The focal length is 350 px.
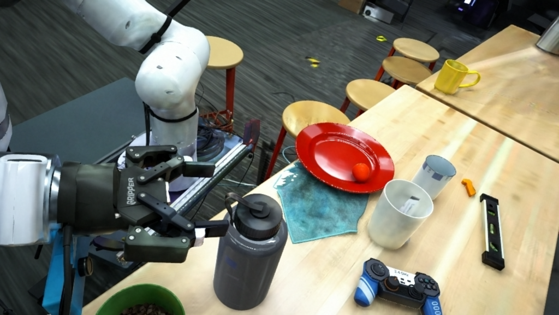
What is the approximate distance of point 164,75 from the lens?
2.130ft

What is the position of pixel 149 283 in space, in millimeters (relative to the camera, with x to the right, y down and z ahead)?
(-212, 204, 563)

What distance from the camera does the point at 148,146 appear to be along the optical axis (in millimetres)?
416

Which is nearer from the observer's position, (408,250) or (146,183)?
(146,183)

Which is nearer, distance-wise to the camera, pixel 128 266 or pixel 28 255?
pixel 128 266

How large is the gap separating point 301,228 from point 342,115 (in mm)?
1037

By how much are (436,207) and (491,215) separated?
130mm

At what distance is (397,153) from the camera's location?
971mm

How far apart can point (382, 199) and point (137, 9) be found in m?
0.60

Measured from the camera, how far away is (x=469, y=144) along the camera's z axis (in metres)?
1.09

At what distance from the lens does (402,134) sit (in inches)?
41.33

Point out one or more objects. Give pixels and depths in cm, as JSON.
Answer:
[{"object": "red plate", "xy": [341, 145], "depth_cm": 93.0}, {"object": "white cup", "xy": [398, 212], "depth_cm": 63.5}, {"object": "green bowl", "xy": [134, 294], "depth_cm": 49.7}]

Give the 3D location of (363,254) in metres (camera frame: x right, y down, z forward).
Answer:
(0.168, 0.192, 0.692)

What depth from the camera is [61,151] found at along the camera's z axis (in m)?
0.96

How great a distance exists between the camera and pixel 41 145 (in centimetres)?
96.0

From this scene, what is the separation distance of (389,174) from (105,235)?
0.69 m

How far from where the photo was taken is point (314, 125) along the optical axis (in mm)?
937

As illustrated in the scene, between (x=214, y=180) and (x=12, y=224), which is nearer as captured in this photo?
(x=12, y=224)
